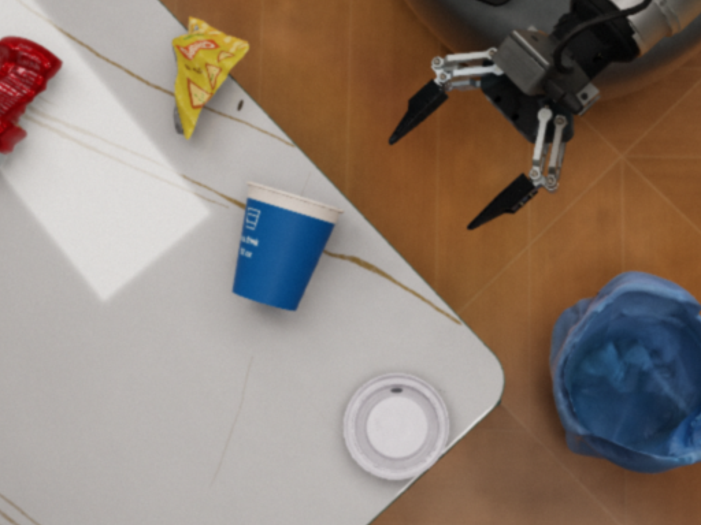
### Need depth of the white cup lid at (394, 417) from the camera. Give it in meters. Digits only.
1.079

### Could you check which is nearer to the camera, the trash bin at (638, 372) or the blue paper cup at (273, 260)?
blue paper cup

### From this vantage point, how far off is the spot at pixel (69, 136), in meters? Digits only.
1.154

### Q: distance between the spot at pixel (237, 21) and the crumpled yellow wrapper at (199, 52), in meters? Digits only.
0.860

